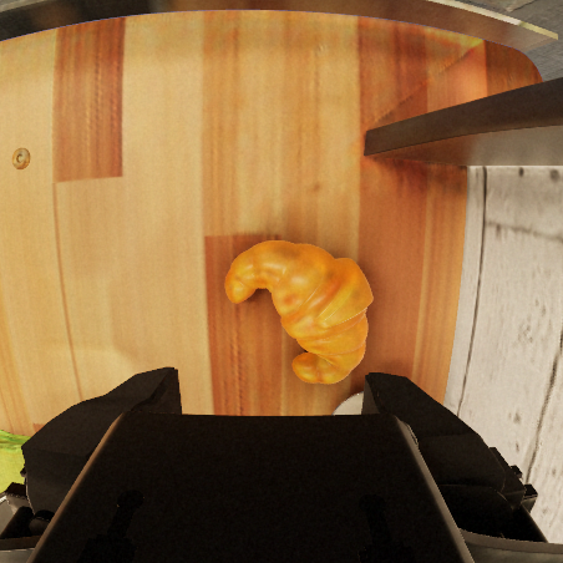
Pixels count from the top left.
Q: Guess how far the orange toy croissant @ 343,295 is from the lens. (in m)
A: 0.135 metres
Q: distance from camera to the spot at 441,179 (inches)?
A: 6.1 inches
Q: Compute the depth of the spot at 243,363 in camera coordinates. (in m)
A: 0.164 metres
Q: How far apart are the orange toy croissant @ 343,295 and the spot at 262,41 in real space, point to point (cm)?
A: 9.8 centimetres
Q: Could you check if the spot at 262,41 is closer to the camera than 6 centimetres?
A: Nope
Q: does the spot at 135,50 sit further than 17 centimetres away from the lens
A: Nope
